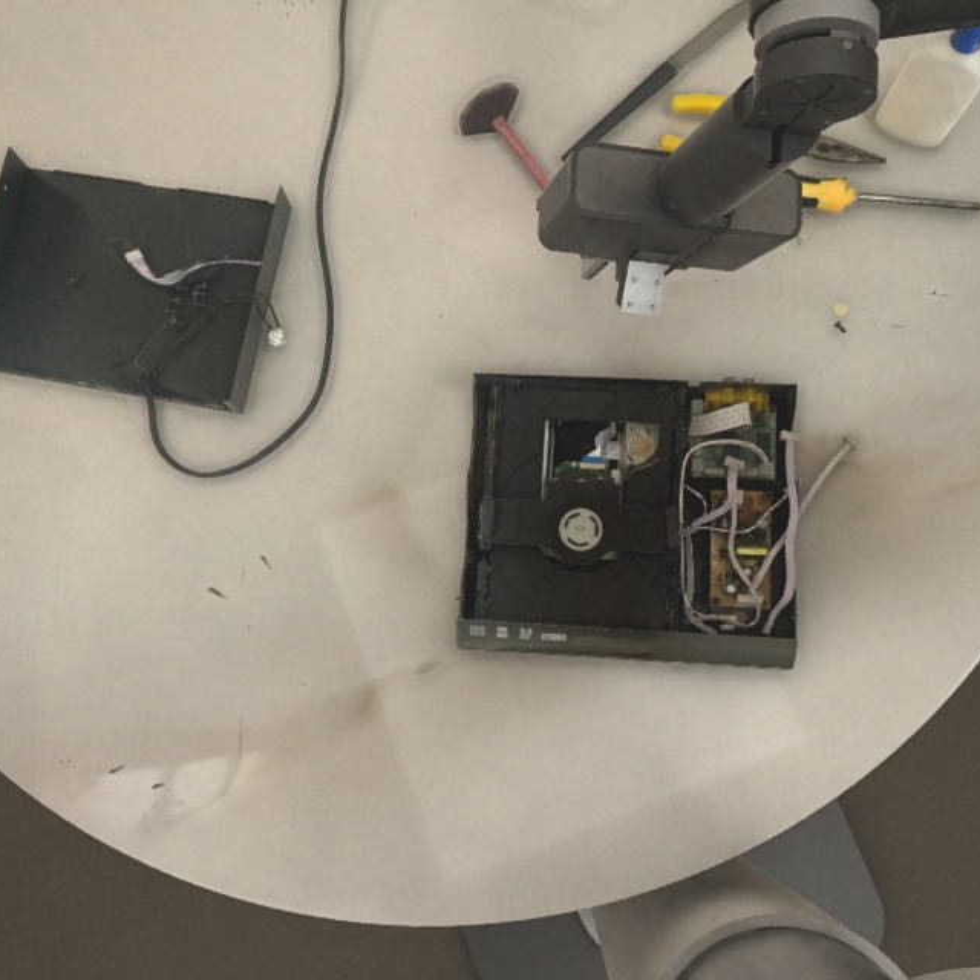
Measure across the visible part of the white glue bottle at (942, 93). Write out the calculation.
Actual size ≈ 5.5 cm
Edges: (902, 68), (966, 109)
Size in pixels = √((966 − 902)² + (109 − 68)²) = 76 px
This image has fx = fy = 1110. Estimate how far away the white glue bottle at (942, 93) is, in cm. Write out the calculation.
Depth = focal length × actual size / size in pixels = 1110 × 5.5 / 76 = 80.3 cm
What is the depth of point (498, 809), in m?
0.783
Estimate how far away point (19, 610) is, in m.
0.844
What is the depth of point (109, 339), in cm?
88.1
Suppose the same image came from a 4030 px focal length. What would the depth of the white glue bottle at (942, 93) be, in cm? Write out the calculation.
Depth = focal length × actual size / size in pixels = 4030 × 5.5 / 76 = 291.6 cm
